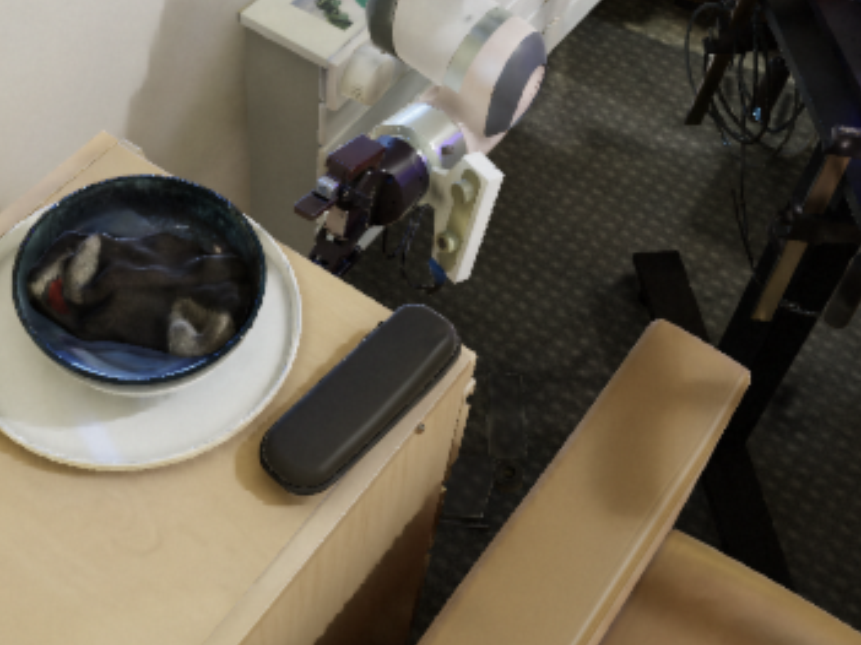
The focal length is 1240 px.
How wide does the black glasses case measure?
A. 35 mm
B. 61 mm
B
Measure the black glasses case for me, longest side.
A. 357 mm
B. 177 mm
B
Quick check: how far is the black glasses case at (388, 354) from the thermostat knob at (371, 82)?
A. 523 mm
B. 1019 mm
A
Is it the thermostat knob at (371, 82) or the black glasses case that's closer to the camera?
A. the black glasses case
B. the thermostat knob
A
